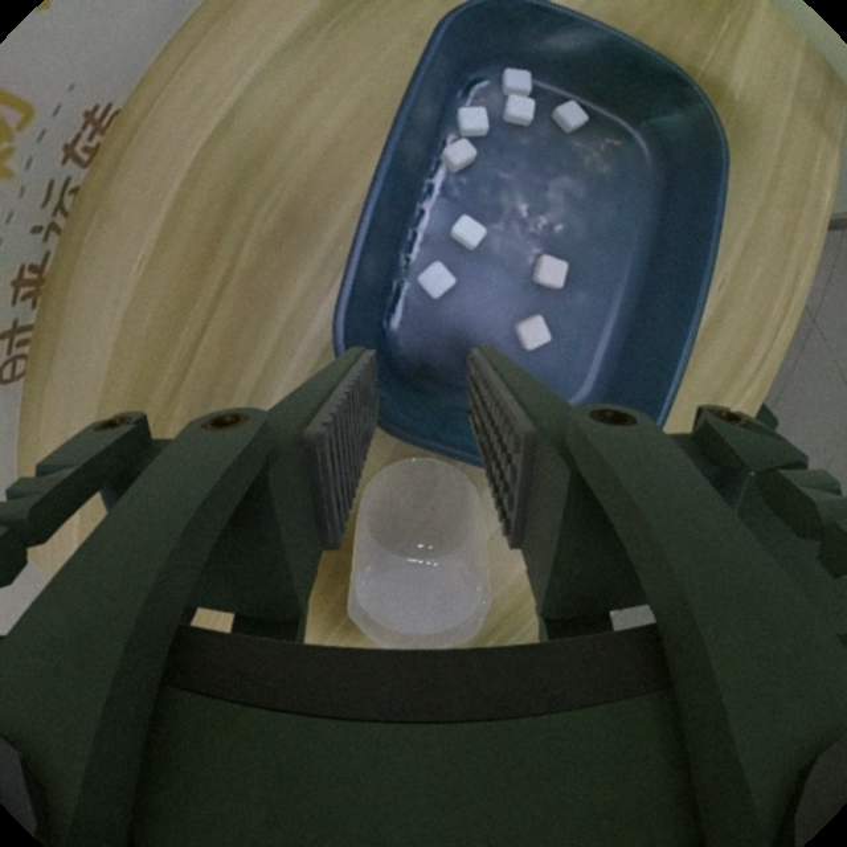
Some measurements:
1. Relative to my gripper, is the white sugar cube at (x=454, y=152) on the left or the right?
right
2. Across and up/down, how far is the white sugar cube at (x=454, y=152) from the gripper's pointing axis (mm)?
17 millimetres right, 104 millimetres up
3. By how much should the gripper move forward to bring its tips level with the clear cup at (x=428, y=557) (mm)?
approx. 11 millimetres
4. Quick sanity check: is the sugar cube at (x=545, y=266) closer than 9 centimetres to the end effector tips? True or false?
false
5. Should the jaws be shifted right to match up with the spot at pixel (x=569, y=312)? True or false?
true
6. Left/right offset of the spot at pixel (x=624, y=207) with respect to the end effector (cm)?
12.4 centimetres right
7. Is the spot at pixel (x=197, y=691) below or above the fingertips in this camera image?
below
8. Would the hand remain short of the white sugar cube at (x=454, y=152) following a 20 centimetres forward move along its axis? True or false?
false
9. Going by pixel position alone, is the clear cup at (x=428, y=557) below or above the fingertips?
below
